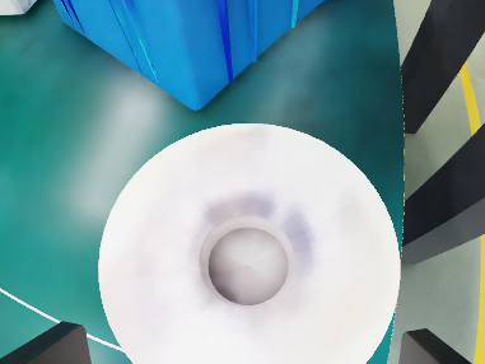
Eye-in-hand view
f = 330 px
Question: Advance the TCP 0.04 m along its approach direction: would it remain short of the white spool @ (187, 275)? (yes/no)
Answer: yes

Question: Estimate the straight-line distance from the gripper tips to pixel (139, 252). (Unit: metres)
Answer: Approximately 0.097 m.

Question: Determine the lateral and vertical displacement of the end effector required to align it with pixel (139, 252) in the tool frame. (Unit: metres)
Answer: The sideways and vertical offset from the gripper's axis to pixel (139, 252) is 0.060 m to the left and 0.013 m up.

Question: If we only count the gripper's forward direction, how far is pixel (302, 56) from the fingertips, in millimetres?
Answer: Something like 274 mm.

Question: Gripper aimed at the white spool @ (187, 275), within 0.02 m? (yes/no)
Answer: no

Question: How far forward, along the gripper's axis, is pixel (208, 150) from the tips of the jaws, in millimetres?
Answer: I'd say 98 mm.

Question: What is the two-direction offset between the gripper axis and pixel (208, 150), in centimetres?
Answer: It's 2.6 cm to the left and 7.0 cm up.

